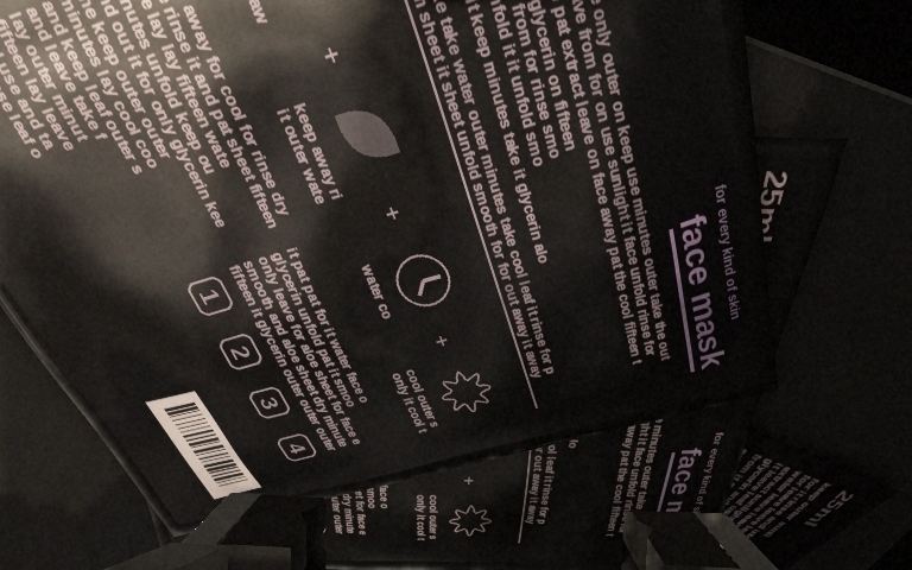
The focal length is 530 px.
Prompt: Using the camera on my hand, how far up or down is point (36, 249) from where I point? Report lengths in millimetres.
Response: 48 up

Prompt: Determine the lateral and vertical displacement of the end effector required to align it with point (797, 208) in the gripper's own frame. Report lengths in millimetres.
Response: 76 to the right / 57 up

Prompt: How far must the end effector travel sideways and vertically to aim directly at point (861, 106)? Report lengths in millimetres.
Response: 87 to the right / 80 up

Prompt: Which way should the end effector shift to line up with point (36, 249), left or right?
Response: left

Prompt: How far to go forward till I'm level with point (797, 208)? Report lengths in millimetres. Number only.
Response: 44

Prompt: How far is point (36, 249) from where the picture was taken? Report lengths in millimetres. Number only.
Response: 120

